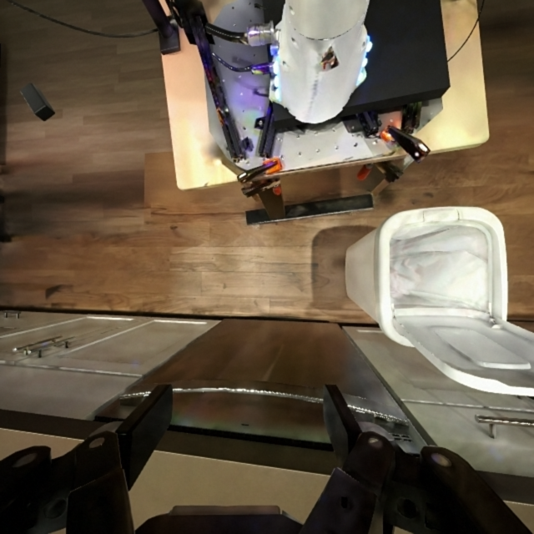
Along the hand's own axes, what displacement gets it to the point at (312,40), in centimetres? right by 7.3 centimeters, up by 38.3 centimeters, forward by 15.1 centimeters
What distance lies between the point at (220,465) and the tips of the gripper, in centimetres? ~27.7 centimeters
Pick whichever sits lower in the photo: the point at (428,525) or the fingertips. the point at (428,525)
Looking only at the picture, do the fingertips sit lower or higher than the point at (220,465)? higher
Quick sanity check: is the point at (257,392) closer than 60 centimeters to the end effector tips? yep
